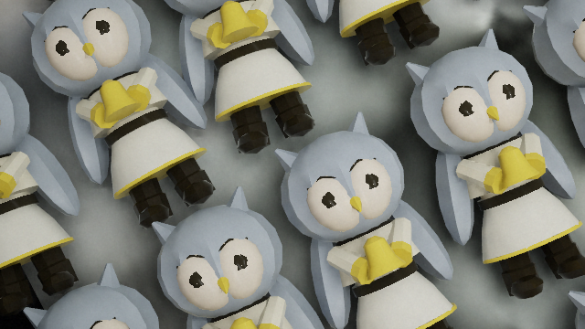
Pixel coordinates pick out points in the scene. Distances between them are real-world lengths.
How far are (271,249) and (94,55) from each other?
6.1 centimetres

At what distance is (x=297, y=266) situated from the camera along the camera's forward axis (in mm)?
212

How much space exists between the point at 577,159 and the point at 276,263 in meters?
0.082

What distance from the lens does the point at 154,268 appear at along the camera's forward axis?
212mm

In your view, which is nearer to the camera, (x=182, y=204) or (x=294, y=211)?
(x=294, y=211)

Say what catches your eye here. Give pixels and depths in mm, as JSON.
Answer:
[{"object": "owl figurine", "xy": [379, 52], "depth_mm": 200}]

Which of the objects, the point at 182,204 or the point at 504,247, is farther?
the point at 182,204

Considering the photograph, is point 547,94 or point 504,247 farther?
point 547,94

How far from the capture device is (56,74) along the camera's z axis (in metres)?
0.197

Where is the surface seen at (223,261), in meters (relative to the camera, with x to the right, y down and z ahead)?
(-0.015, 0.021, 0.183)

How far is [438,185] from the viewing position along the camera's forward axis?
0.203 metres

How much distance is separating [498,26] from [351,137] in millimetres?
57

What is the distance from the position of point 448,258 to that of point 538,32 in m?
0.059

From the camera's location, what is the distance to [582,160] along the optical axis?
0.213 m

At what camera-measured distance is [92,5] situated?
0.641 feet

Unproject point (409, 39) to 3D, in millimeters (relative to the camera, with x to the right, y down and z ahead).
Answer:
(29, -31, 206)

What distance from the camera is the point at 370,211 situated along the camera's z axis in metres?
0.187

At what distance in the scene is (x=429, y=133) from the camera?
19.8 centimetres
